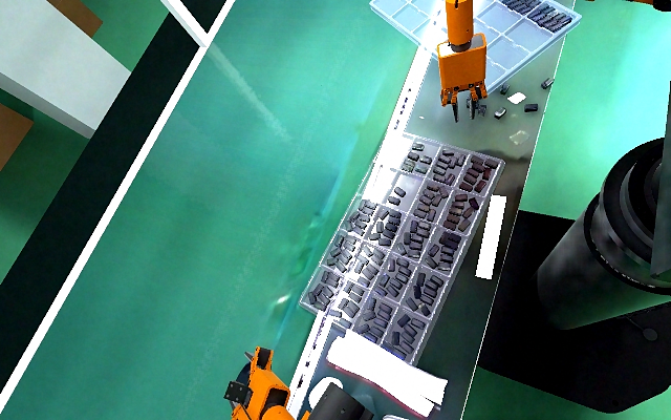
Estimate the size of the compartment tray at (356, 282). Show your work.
True size ≈ 48.4 cm
Edges: (357, 333), (442, 142)
Apparent size = sqrt((442 - 357)^2 + (333 - 142)^2) = 209 px
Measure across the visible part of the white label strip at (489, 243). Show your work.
True size ≈ 18.4 cm
Edges: (483, 277), (498, 196)
Apparent size = sqrt((498 - 483)^2 + (277 - 196)^2) = 82 px
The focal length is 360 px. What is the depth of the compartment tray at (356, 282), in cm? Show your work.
Distance = focal length * true size / apparent size = 360 * 48.4 / 209 = 83.4 cm
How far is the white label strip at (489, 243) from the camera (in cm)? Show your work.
Distance = focal length * true size / apparent size = 360 * 18.4 / 82 = 80.8 cm
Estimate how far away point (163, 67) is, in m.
1.387
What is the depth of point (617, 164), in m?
0.405
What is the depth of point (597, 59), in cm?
158.3
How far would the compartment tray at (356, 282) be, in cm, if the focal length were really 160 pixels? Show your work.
Distance = focal length * true size / apparent size = 160 * 48.4 / 209 = 37.1 cm
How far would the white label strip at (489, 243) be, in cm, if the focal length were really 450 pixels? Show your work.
Distance = focal length * true size / apparent size = 450 * 18.4 / 82 = 101.0 cm
